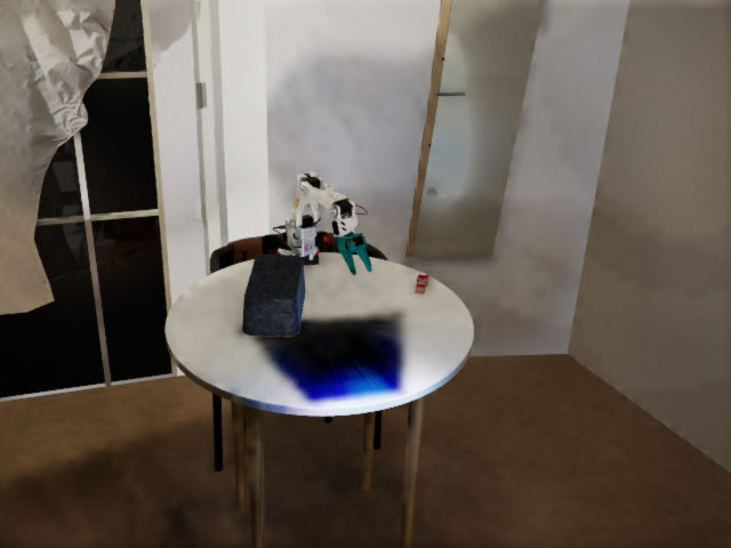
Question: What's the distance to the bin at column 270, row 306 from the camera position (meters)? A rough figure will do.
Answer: Around 1.8 meters

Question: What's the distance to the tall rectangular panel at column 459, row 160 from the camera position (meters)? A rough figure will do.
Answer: Around 2.8 meters

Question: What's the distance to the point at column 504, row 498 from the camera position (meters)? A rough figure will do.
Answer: Around 2.5 meters

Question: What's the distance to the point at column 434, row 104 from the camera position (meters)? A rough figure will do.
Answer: Around 2.7 meters

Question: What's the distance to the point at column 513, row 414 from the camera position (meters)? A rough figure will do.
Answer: Around 2.8 meters

